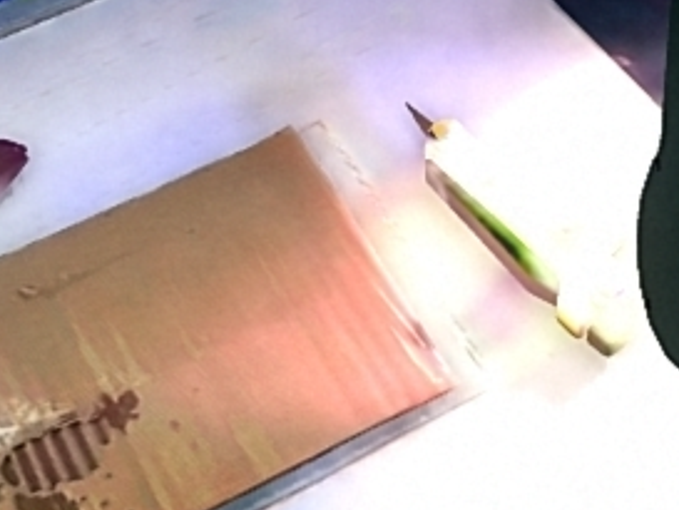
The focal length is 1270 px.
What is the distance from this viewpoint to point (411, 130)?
26.03 inches

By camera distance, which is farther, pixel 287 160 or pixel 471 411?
pixel 287 160

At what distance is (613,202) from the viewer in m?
0.625

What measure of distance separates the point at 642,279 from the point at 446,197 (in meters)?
0.256

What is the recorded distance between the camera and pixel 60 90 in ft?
2.283

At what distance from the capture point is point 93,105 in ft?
2.257

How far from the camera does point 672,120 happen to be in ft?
1.161

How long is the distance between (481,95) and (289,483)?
0.238 m

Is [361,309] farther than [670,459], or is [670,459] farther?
[361,309]

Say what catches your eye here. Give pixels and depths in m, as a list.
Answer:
- brown cardboard sheet (262, 357): 0.580 m

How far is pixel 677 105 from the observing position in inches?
13.79

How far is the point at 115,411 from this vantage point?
1.866 ft

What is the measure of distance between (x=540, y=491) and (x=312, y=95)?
0.252 m

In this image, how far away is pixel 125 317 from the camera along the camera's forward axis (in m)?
0.600

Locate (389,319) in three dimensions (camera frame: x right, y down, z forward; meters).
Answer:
(0.023, 0.030, 0.587)

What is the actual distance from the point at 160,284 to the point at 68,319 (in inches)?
1.79

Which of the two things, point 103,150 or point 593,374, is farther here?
point 103,150

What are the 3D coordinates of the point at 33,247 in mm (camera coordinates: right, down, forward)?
(-149, -3, 630)
